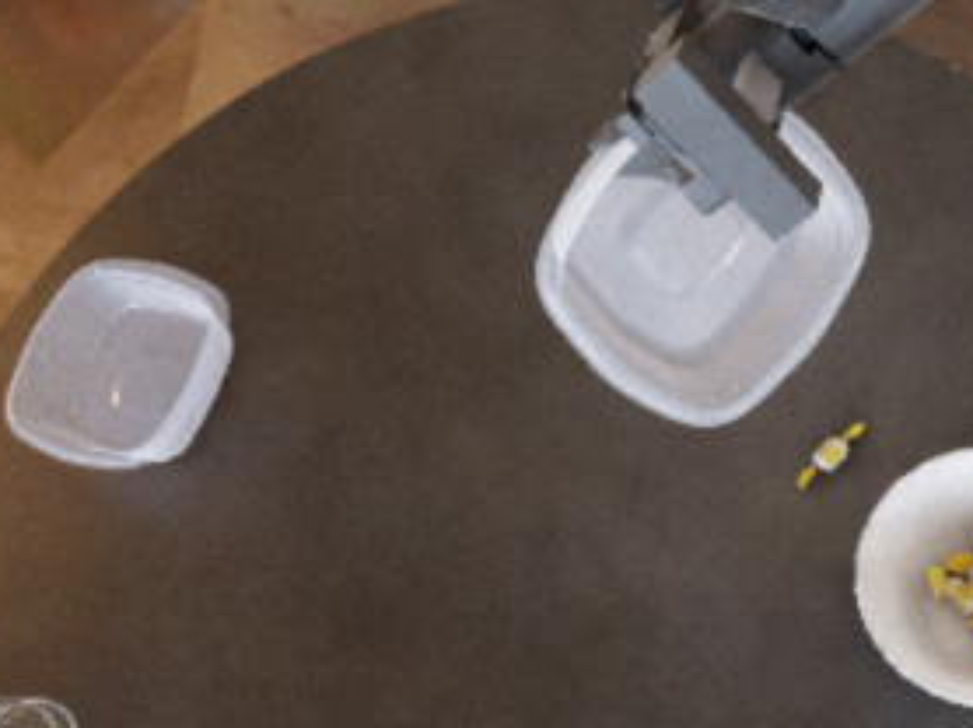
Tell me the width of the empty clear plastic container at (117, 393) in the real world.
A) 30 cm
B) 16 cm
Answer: B
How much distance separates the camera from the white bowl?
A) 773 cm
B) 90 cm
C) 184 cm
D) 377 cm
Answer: B
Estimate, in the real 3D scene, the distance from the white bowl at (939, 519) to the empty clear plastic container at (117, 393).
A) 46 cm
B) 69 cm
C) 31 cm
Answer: B
